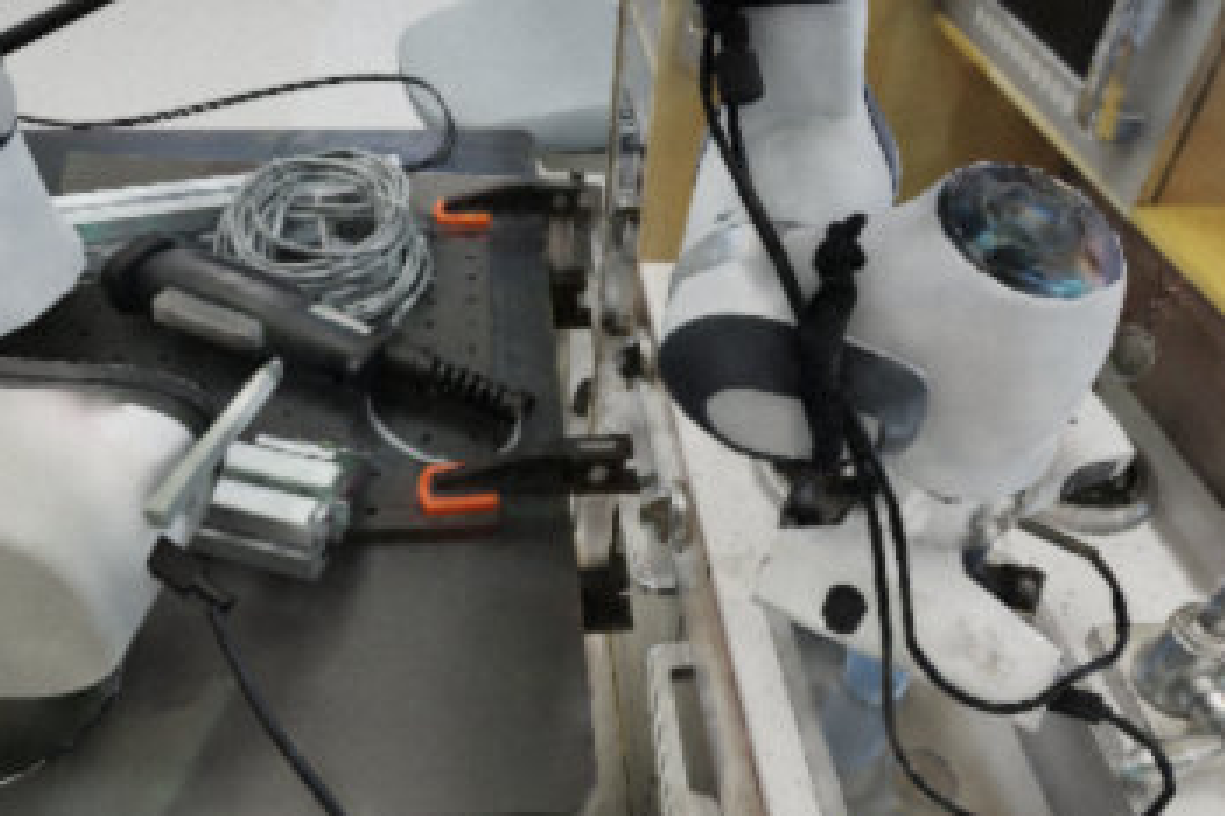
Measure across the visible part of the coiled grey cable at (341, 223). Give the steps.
Actual span ≈ 12.2 cm
Endpoints: (246, 178), (419, 261)
Span in the image = √((419 − 246)² + (261 − 178)²) = 192 px
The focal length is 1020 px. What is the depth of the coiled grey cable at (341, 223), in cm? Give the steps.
Depth = focal length × actual span ÷ span in the image = 1020 × 12.2 ÷ 192 = 64.8 cm
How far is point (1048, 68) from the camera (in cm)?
66.9
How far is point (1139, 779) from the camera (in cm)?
54.3
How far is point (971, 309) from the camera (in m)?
0.362
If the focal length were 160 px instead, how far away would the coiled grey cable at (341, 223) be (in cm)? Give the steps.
Depth = focal length × actual span ÷ span in the image = 160 × 12.2 ÷ 192 = 10.2 cm
